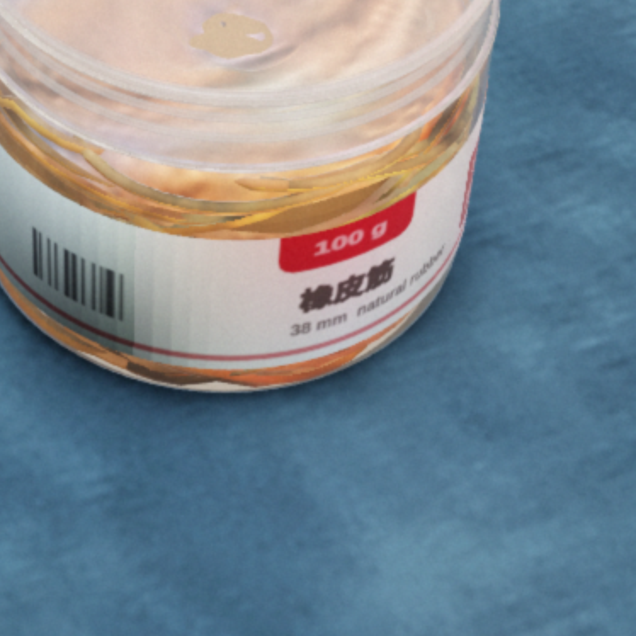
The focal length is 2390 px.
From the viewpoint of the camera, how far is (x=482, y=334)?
39.4 centimetres

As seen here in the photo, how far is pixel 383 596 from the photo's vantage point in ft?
1.178

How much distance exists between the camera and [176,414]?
1.243 ft

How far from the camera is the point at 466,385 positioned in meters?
0.387

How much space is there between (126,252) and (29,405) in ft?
0.120

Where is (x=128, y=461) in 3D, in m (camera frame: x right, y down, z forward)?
(-0.029, 0.022, 0.372)

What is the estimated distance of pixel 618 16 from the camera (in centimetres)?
44.9

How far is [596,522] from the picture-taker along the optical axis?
1.216 feet

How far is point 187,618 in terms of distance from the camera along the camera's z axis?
35.4cm

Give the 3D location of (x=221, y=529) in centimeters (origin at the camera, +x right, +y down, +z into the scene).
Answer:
(-1.5, 3.2, 36.5)

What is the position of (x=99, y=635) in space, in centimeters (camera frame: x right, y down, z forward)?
(-3.2, 4.6, 35.1)

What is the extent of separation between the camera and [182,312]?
36.3cm

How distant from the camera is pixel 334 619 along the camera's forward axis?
0.356 metres
